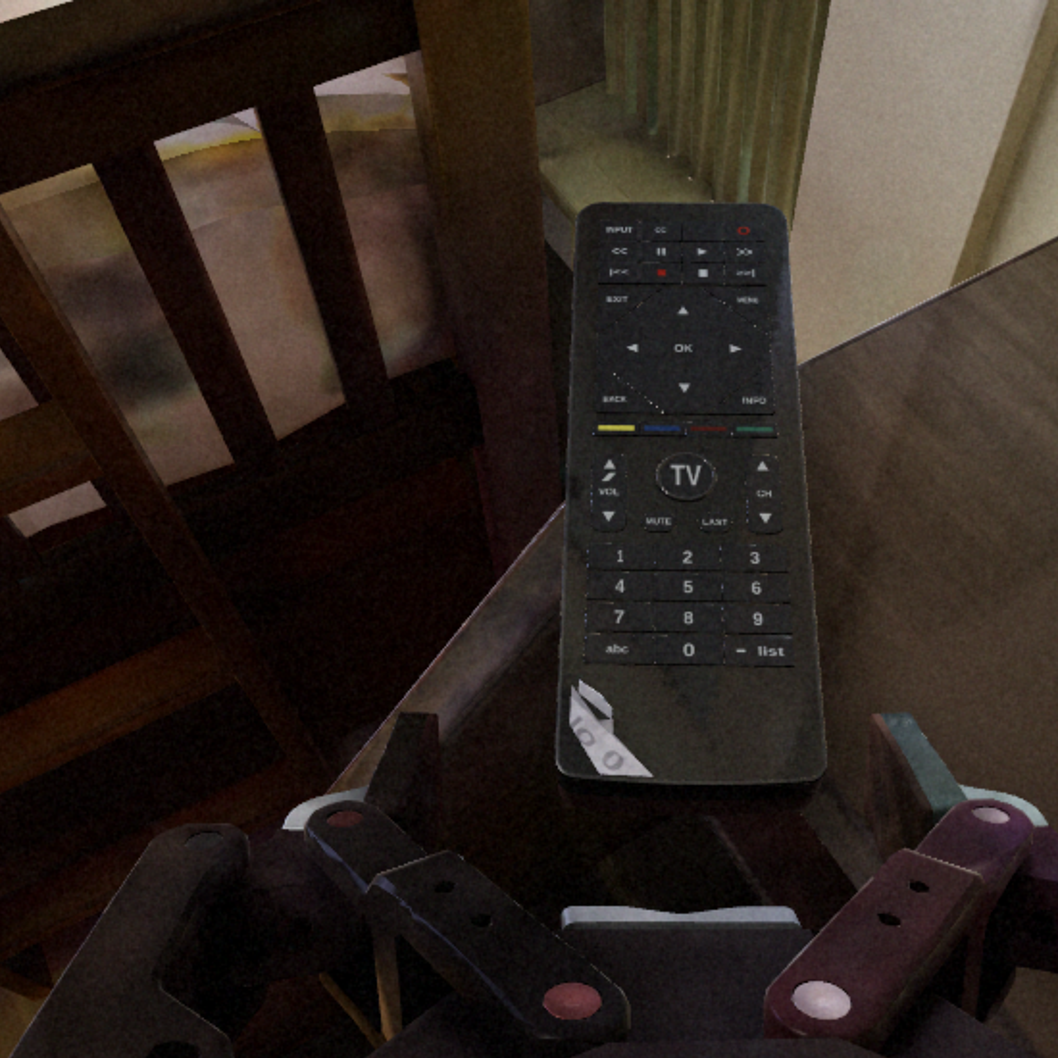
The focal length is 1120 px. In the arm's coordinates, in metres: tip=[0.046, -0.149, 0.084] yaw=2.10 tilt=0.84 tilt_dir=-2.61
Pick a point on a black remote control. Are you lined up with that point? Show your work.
Black remote control: at (683, 491)
Where the gripper would land, going straight down: (651, 748)
Offset right in the picture: about 0.008 m
Offset up in the picture: about 0.057 m
Picture right, in the arm's axes = (cos(yaw), sin(yaw)) = (cos(2.10), sin(2.10)) = (-0.505, 0.863)
Picture up, in the arm's axes = (-sin(yaw), cos(yaw)) = (-0.863, -0.505)
Move = offset right * picture right + offset up * picture up = 0.008 * (-0.505, 0.863) + 0.057 * (-0.863, -0.505) = (-0.053, -0.022) m
New position = tip + move = (0.046, -0.149) + (-0.053, -0.022) = (-0.007, -0.171) m
Distance to move = sqrt((-0.053)^2 + (-0.022)^2) = 0.057 m
Lined up (within 0.02 m)? 0.057 >= 0.02, so no
